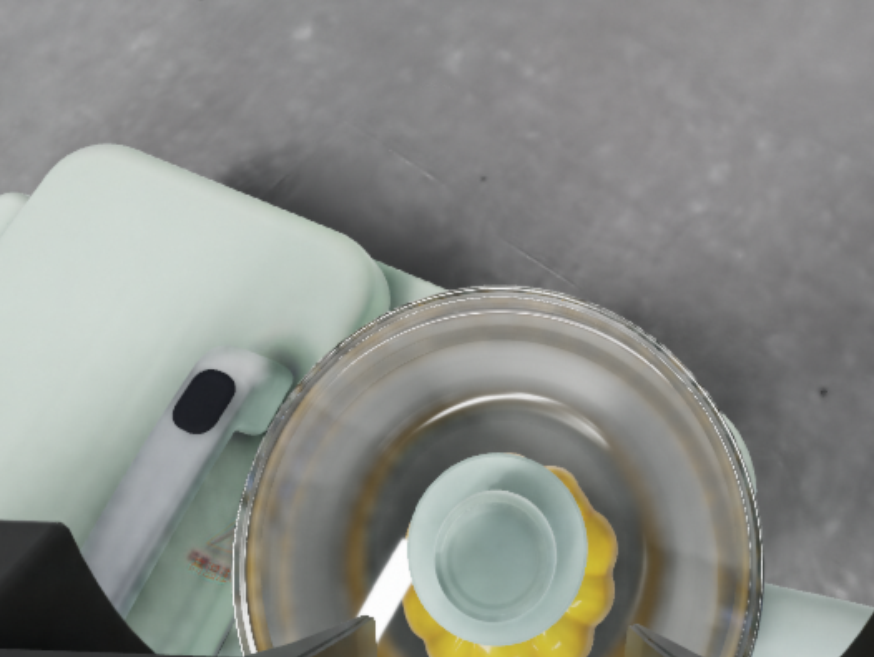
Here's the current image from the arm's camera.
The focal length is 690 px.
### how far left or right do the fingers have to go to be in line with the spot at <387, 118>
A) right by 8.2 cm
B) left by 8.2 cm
B)

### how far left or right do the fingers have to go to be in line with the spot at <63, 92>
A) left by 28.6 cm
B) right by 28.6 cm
A)

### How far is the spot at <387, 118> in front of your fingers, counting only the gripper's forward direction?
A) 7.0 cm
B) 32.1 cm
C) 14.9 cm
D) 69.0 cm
B)

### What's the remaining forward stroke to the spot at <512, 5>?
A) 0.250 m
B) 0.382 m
B)

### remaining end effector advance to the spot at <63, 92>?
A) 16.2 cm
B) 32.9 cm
B)

